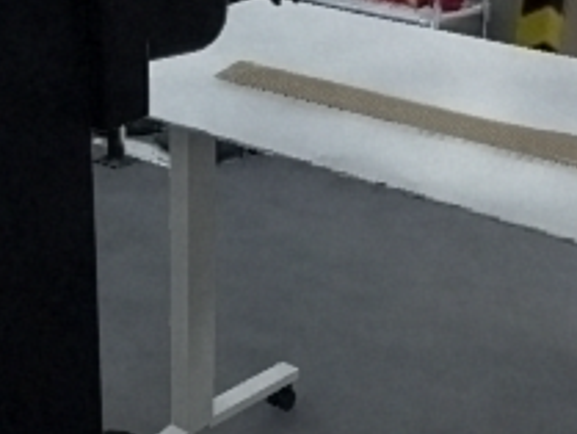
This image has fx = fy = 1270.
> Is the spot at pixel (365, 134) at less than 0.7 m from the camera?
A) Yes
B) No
B
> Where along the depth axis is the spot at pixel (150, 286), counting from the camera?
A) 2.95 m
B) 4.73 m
A
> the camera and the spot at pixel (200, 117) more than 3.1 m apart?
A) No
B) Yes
A
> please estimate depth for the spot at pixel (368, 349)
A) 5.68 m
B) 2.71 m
B
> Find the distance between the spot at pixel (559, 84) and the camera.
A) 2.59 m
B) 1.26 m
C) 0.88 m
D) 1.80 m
D
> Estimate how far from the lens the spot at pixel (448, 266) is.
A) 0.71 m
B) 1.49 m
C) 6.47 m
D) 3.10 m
D
